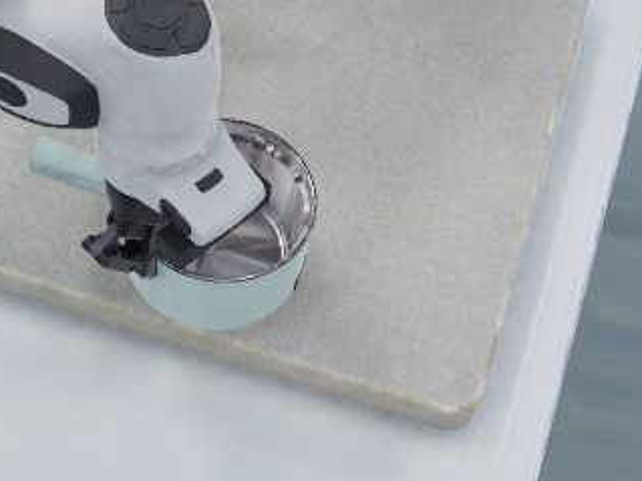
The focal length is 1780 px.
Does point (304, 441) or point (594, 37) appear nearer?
point (304, 441)

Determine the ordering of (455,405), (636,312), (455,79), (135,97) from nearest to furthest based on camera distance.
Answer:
(135,97) → (455,405) → (455,79) → (636,312)

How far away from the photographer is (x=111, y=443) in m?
1.547

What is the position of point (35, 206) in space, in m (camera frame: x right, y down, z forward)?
(-0.258, -0.031, 1.606)

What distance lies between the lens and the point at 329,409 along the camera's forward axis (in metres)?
1.583

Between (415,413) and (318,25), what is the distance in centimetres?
41.2

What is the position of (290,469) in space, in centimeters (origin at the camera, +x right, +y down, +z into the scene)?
(-2.6, 19.8, 155.1)

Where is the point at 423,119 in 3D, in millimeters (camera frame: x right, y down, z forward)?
(98, -115, 1696)

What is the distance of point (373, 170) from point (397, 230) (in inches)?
2.67

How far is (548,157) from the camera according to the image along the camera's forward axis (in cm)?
174.3

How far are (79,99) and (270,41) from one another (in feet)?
1.839

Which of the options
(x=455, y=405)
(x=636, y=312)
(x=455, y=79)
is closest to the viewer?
(x=455, y=405)

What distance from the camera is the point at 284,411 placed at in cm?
157.8

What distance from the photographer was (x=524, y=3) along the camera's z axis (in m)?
1.781

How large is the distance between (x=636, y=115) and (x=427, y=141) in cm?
113.8

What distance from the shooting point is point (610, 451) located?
2.455 metres

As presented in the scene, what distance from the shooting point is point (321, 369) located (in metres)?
1.555

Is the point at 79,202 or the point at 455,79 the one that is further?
the point at 455,79

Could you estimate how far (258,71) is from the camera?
5.598ft

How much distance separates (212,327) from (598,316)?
117.4 centimetres

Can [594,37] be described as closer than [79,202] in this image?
No

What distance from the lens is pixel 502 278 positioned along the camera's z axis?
1.616 meters

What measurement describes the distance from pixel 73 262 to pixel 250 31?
1.012ft
